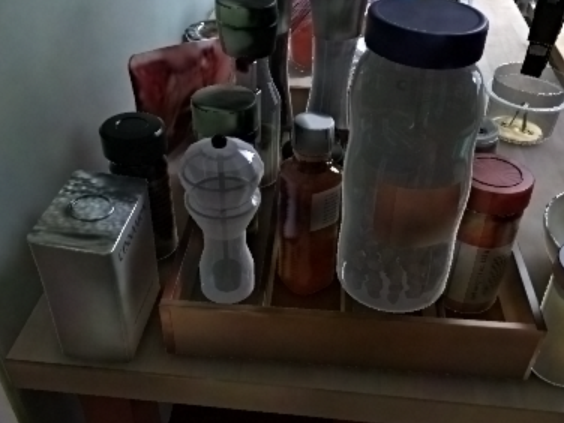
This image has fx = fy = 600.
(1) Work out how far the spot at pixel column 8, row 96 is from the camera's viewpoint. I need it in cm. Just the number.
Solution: 42.0
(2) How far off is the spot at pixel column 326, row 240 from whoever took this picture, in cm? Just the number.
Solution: 45.4
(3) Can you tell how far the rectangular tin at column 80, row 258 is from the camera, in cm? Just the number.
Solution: 37.0
